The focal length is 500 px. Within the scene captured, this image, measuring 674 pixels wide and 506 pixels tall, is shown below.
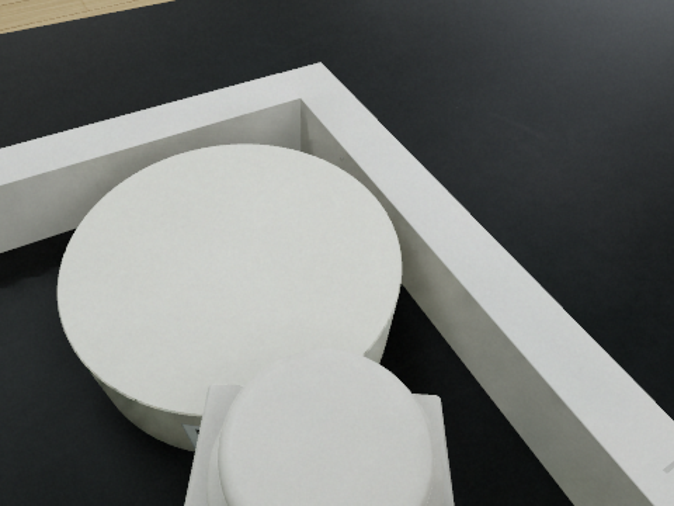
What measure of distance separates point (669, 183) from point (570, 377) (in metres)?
0.14

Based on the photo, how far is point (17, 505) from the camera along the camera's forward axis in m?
0.13

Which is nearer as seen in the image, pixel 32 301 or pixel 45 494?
pixel 45 494

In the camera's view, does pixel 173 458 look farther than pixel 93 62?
No

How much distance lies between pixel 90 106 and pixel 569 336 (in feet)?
0.74

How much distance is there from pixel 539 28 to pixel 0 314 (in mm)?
312

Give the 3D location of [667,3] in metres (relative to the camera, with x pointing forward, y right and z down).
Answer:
(0.330, 0.211, -0.160)

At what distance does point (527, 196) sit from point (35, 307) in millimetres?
192

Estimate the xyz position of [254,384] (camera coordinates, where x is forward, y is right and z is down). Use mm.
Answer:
(47, -8, 13)

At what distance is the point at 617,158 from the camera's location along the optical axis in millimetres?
229

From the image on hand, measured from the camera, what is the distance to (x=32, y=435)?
0.456 ft

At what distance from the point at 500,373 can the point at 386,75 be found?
17.6 cm

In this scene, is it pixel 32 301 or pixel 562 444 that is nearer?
pixel 562 444

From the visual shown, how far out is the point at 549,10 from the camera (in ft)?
1.04

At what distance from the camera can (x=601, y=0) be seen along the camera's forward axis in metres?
0.33

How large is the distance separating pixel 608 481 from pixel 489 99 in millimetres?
188

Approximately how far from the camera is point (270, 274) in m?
0.14

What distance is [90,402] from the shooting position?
0.15 metres

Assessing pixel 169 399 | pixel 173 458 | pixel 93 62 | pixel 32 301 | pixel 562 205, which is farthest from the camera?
pixel 93 62

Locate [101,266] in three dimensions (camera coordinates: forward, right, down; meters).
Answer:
(0.140, -0.067, 0.004)

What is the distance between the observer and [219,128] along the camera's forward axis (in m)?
0.19

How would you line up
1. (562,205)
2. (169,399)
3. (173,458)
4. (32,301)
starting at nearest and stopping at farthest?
(169,399), (173,458), (32,301), (562,205)

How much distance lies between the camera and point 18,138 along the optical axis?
0.22m
